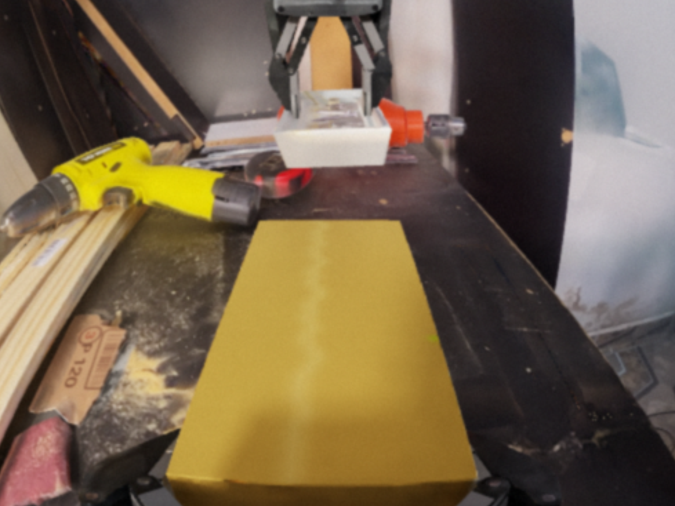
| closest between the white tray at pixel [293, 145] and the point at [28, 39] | white tray at pixel [293, 145] |
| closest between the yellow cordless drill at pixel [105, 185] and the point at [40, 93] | yellow cordless drill at pixel [105, 185] |
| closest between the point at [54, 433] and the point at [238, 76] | point at [54, 433] |
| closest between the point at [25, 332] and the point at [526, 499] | point at [526, 499] |
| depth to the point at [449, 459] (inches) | 4.2 |
